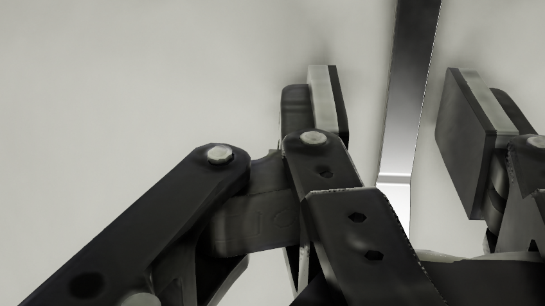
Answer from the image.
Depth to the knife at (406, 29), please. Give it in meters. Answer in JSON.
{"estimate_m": 0.16}
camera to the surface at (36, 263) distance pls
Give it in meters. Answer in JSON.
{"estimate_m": 0.20}
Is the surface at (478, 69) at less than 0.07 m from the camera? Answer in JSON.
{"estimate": false}
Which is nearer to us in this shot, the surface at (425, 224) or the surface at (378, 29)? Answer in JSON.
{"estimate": "surface at (378, 29)"}
